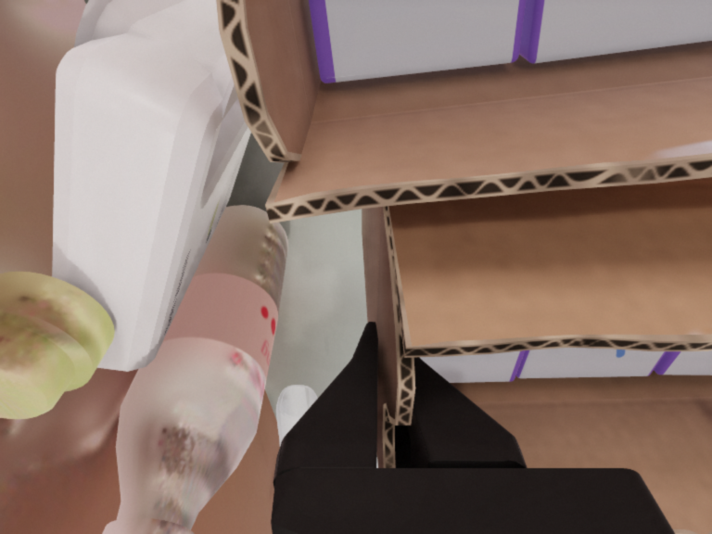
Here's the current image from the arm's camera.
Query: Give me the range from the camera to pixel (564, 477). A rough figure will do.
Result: ~0.08 m.
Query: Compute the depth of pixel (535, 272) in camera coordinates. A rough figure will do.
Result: ~0.09 m.
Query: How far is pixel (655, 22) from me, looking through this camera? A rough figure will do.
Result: ~0.12 m.
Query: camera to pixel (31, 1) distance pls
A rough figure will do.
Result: ~0.19 m.
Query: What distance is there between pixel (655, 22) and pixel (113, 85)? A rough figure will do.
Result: ~0.15 m.
